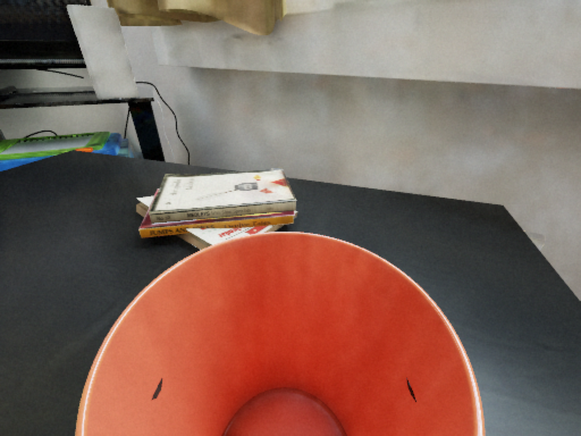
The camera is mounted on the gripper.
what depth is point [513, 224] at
371 mm.
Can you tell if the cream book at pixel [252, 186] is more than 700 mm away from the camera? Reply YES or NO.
NO.
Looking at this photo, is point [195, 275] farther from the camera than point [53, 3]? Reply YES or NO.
NO.
